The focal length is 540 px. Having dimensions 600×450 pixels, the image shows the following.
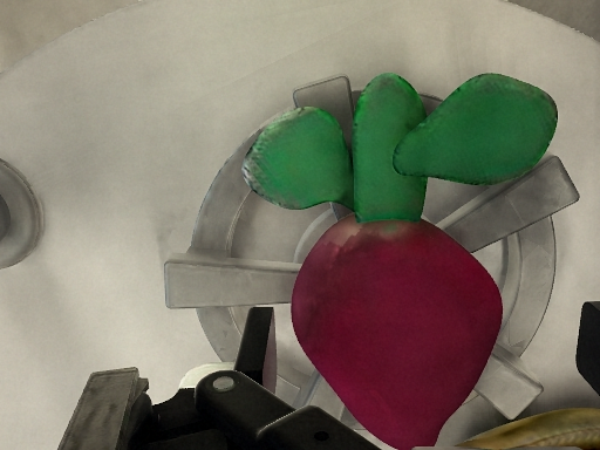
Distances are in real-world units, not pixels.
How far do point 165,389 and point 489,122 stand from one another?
0.162m

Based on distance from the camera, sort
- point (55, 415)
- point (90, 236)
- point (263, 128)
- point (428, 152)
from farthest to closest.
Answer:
point (55, 415) → point (90, 236) → point (263, 128) → point (428, 152)

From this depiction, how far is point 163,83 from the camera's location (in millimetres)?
187

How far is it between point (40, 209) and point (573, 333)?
0.208 meters

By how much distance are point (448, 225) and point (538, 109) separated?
0.049 m

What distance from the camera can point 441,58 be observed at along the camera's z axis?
0.602 feet

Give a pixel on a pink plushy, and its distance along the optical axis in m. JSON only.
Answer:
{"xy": [421, 333], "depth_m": 0.142}

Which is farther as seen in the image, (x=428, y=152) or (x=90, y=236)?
(x=90, y=236)

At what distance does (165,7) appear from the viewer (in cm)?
18.0

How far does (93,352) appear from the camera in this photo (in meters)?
0.218

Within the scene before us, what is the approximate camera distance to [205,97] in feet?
0.618

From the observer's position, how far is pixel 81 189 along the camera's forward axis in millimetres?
199

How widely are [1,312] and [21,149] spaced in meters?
0.067

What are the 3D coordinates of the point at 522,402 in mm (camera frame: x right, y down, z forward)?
(78, 63, 192)

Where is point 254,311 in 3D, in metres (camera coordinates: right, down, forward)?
(-0.012, 0.024, 0.149)

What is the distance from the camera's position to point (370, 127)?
0.150 metres

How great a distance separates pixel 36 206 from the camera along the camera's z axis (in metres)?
0.197

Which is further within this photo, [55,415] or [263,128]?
[55,415]
